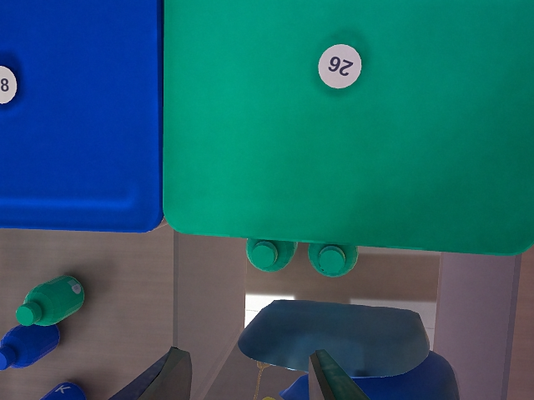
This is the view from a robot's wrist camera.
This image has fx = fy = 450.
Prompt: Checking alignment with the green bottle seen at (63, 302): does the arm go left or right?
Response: Left

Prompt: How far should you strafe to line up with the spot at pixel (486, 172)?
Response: Right: 7.2 cm

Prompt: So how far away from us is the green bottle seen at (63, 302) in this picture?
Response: 27.8 cm

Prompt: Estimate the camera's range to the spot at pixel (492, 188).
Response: 13.6 cm

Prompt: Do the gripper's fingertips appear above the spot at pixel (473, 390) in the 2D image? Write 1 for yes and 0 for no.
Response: 1

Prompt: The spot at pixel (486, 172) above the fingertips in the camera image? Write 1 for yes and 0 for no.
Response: 1

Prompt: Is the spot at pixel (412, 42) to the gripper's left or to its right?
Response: Right

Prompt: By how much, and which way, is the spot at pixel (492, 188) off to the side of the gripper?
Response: Right: 7.4 cm

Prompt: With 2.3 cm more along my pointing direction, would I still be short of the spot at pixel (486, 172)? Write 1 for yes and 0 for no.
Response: 1

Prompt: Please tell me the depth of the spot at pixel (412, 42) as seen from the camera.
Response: 13.6 cm

